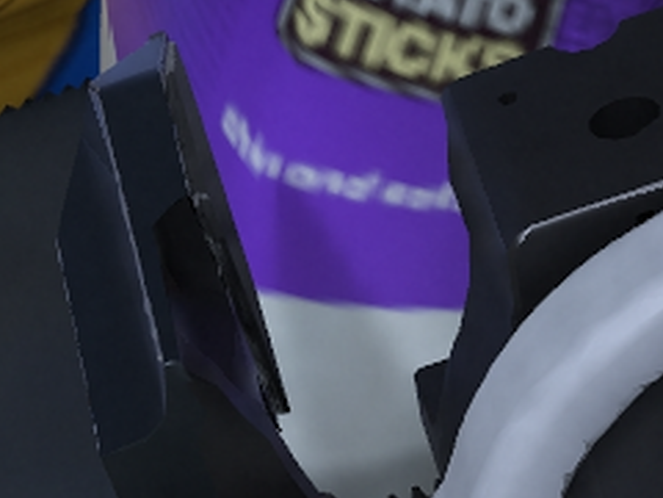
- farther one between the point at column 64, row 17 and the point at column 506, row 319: the point at column 64, row 17
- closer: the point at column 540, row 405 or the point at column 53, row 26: the point at column 540, row 405
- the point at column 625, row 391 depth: 0.282 m
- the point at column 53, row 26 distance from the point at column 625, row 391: 0.388 m
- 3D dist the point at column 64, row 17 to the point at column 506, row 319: 0.374 m
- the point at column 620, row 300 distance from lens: 0.281 m
